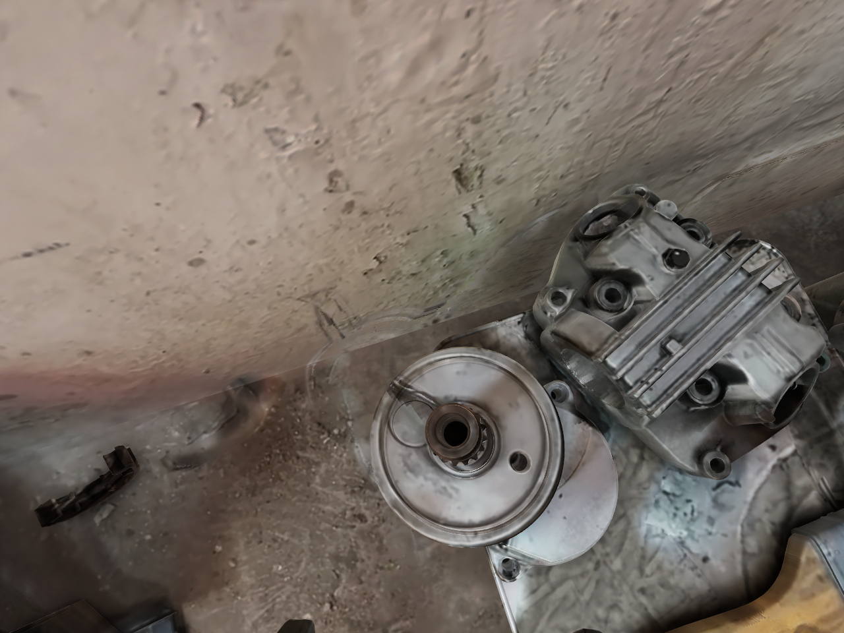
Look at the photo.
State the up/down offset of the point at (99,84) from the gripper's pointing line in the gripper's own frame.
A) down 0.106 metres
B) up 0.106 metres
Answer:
B) up 0.106 metres
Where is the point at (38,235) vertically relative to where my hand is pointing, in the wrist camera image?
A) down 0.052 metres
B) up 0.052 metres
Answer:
B) up 0.052 metres
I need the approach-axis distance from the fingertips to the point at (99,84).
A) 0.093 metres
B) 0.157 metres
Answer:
A) 0.093 metres
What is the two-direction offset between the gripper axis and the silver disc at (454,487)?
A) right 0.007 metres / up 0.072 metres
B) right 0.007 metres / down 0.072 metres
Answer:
B) right 0.007 metres / down 0.072 metres
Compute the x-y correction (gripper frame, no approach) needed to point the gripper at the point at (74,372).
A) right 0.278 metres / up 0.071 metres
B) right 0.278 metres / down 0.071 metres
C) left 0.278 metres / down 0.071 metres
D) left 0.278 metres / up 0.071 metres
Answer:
C) left 0.278 metres / down 0.071 metres
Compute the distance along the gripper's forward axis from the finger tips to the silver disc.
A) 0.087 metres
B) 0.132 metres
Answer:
B) 0.132 metres
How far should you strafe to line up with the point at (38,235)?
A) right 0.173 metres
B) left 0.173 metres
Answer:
B) left 0.173 metres
